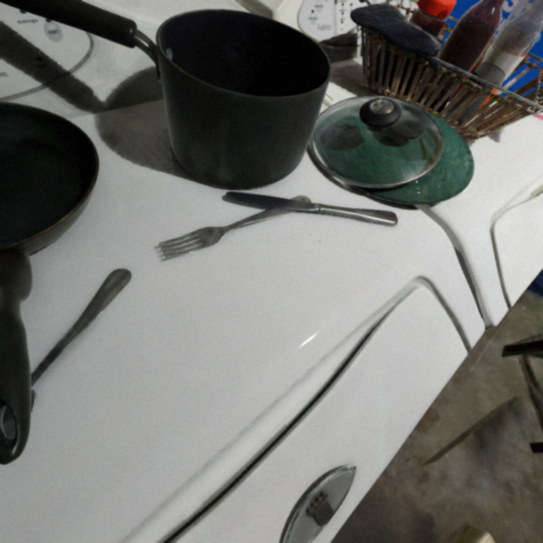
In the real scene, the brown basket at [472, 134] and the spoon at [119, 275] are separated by 61.2 cm, point to point.
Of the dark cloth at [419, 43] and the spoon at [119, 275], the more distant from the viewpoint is the dark cloth.
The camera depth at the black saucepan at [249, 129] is 28.3 cm.
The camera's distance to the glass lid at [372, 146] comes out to 38.3 cm.
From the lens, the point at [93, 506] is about 18.5 cm away.
